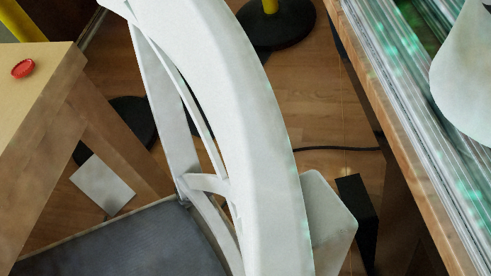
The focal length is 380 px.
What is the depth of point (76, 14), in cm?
177.3
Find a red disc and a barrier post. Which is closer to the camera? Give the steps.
Red disc: at (27, 68), depth ≈ 49.1 cm
Barrier post: at (22, 25), depth ≈ 99.0 cm
Comparison: 49.1 < 99.0
Answer: red disc
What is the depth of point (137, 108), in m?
1.426
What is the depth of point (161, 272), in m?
0.599
